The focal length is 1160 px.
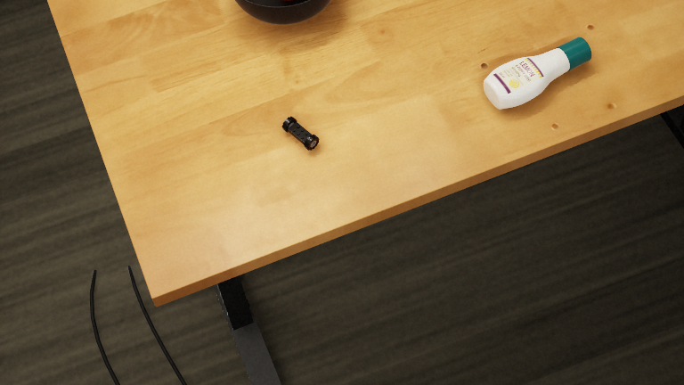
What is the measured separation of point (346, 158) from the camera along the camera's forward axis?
1503 millimetres

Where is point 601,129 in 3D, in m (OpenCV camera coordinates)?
(0.337, -0.081, 1.508)

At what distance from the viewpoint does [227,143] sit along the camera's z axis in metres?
1.53

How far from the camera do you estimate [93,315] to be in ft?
7.29

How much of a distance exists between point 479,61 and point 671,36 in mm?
261

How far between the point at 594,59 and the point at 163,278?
2.099 ft

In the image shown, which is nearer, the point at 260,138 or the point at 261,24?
the point at 260,138

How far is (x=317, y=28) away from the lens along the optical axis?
1.62 meters

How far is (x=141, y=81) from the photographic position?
159.1 centimetres

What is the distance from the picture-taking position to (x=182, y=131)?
154.2 cm

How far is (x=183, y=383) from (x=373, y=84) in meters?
0.83

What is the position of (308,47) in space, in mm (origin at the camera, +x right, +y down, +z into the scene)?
(-46, -199, 1602)

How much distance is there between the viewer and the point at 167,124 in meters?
1.55

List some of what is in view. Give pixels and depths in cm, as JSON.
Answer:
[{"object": "white bottle", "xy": [535, 72], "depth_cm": 150.9}]

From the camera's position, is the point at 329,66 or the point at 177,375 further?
the point at 177,375

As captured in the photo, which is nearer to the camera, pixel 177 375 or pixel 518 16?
pixel 518 16

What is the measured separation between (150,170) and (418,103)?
363 mm

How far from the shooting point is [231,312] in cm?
210.3
